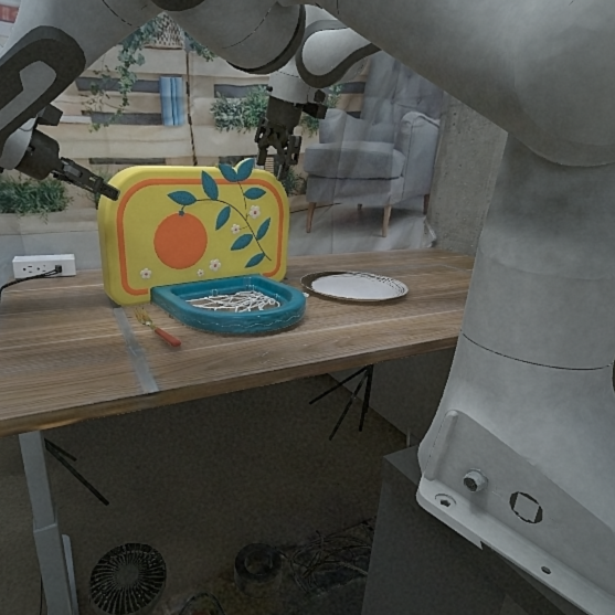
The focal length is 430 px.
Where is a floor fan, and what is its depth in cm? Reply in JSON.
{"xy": [123, 595], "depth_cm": 115.1}
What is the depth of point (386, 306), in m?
0.951
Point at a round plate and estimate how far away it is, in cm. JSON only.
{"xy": [360, 284], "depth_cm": 111.3}
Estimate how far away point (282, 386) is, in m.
2.378
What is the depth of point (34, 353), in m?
0.662
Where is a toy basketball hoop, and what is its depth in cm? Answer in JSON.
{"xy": [191, 213], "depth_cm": 89.9}
